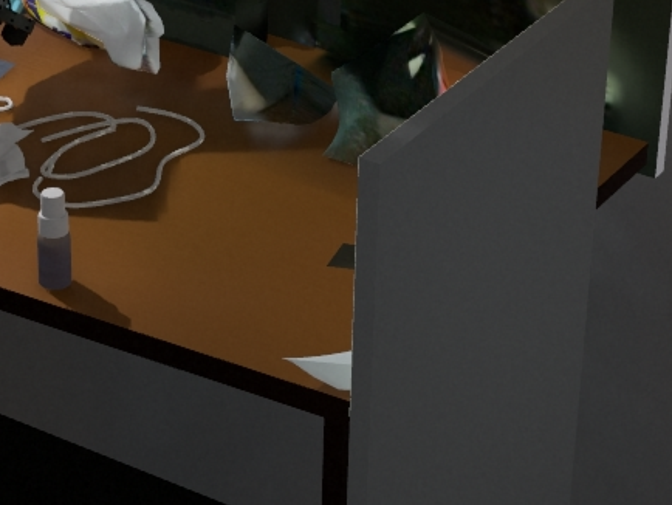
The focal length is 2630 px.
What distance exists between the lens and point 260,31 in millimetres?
2788

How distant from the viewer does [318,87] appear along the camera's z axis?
2667 mm

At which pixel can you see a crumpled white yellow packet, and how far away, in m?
(138, 37), 2.679 m

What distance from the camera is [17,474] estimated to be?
339.4cm

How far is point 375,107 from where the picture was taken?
2.565 meters

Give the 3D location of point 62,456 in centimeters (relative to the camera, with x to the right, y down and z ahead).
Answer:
(-35.6, 26.5, 343.2)

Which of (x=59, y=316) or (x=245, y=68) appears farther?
(x=245, y=68)

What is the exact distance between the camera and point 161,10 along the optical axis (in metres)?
2.787

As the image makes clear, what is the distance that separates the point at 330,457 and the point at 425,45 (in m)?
0.455

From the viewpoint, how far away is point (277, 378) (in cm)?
225.3

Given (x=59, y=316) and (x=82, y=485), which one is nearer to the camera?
(x=59, y=316)

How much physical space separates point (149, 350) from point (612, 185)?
535 millimetres

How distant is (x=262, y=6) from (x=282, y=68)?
0.441ft

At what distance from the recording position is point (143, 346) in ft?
7.589

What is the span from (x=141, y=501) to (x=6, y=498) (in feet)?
0.561

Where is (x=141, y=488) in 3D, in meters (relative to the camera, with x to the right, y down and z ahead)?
(-0.249, 0.302, 3.376)

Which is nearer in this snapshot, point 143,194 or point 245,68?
point 143,194

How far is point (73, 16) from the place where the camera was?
2.711m

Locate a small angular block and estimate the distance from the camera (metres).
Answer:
[277, 93], 2.650 metres
